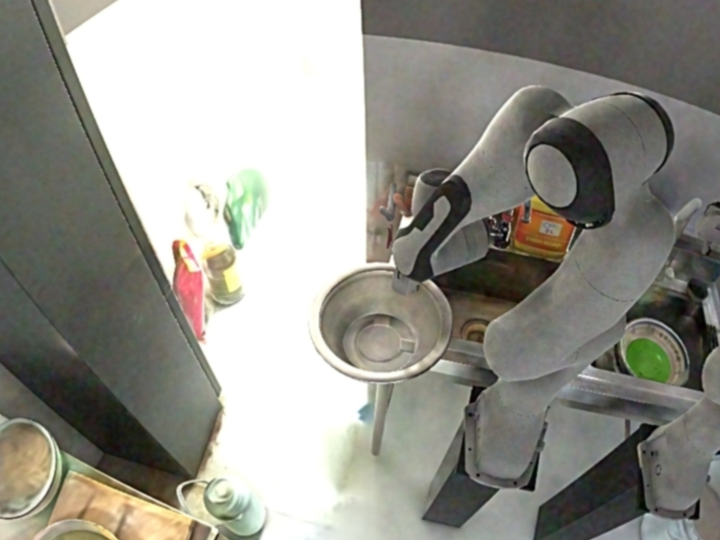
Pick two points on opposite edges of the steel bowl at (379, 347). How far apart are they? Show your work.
Physical span ≈ 30.3 cm
Opposite edges: (314, 296), (444, 353)
Span in the image = √((444 − 314)² + (353 − 296)²) = 142 px
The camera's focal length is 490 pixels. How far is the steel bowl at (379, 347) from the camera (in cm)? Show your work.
Distance from the camera = focal length × physical span / span in the image = 490 × 30.3 / 142 = 104.6 cm
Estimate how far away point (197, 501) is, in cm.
170.2
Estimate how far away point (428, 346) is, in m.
1.04
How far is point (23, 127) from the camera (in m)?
0.72
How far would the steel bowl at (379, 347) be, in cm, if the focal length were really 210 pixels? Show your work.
Distance from the camera = focal length × physical span / span in the image = 210 × 30.3 / 142 = 44.8 cm
